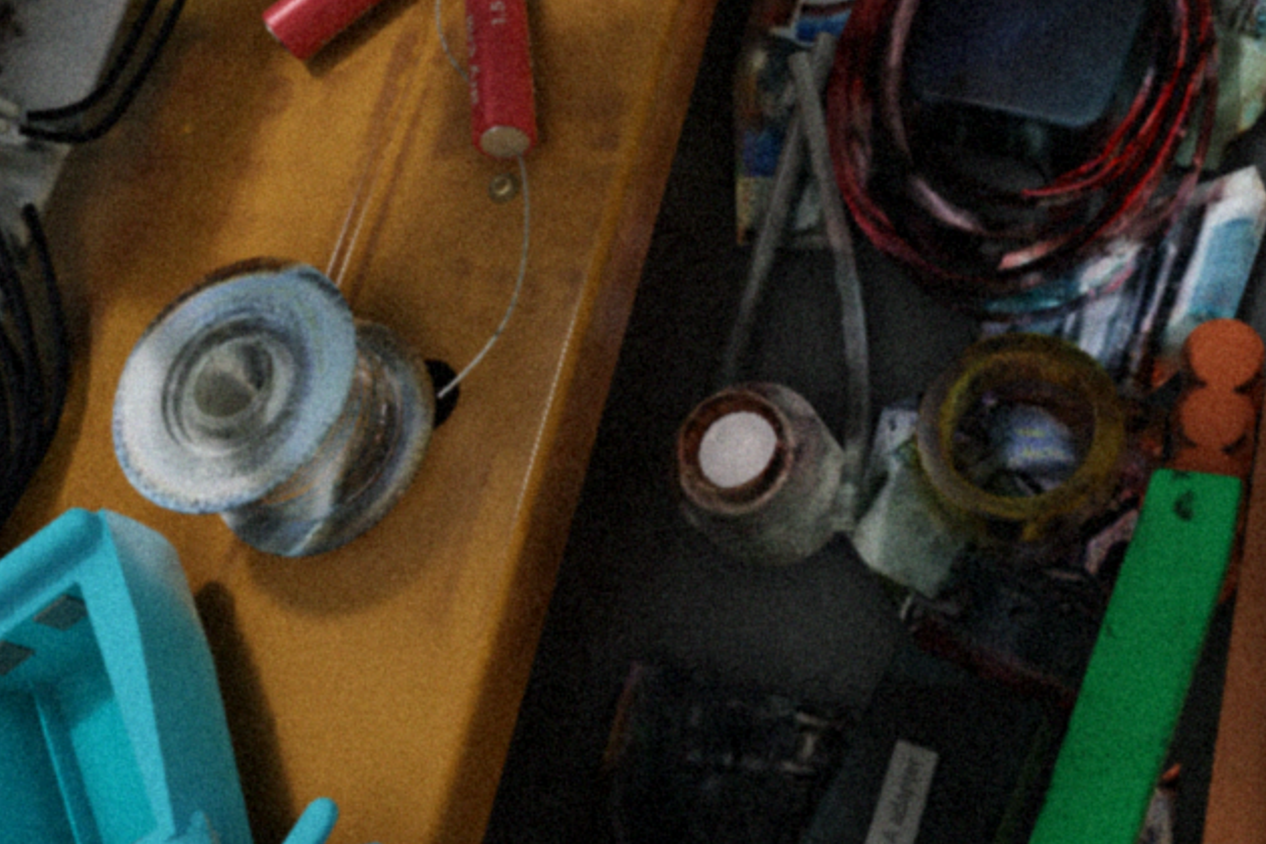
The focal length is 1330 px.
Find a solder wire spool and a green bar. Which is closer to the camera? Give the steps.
Solder wire spool: at (228, 361), depth: about 27.2 cm
Green bar: at (1118, 724), depth: about 31.8 cm
Compare the depths: 27.2 < 31.8
Answer: solder wire spool
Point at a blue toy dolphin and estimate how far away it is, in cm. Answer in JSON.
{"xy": [65, 637], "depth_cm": 26.5}
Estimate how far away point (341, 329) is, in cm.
26.1
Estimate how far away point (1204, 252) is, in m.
0.384
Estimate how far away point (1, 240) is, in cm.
31.4
